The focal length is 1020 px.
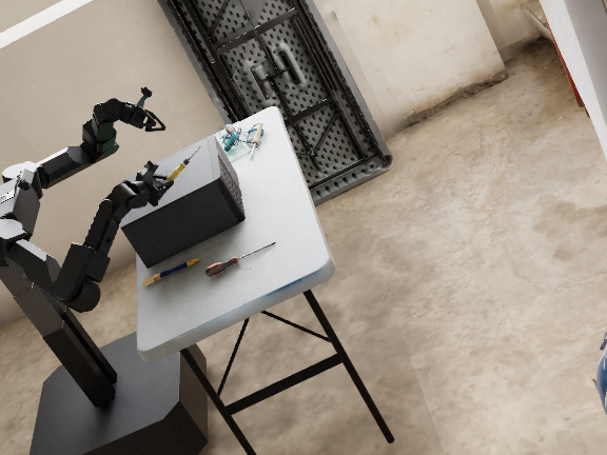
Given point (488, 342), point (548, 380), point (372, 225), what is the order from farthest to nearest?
point (372, 225), point (488, 342), point (548, 380)

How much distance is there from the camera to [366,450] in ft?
10.56

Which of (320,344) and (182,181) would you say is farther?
(320,344)

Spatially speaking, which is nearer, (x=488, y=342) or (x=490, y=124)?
(x=488, y=342)

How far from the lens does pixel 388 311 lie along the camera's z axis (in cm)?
375.7

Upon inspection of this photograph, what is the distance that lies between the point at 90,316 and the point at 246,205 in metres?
1.71

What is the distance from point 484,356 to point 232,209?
947mm

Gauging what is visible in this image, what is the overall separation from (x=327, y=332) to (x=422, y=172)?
162.8cm

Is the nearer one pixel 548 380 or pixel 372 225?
pixel 548 380

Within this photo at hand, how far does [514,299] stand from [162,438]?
1281mm

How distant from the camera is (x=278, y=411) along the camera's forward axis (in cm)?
356.8

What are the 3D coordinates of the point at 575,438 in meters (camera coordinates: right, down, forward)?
(0.762, 0.592, 2.888)

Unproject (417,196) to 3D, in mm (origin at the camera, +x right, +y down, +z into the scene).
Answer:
(480, -131, 4313)

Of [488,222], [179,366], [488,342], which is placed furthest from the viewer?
[488,222]

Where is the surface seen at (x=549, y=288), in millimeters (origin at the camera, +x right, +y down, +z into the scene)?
(826, 203, 3459)

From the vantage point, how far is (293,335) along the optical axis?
3901 mm

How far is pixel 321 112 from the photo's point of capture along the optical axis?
454.7 cm

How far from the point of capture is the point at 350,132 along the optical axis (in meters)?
4.55

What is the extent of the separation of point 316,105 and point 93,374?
1.62m

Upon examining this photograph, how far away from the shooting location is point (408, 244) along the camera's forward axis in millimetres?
4052

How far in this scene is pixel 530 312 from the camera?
340.4 centimetres

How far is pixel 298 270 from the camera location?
9.361 ft

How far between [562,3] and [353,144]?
1.70m
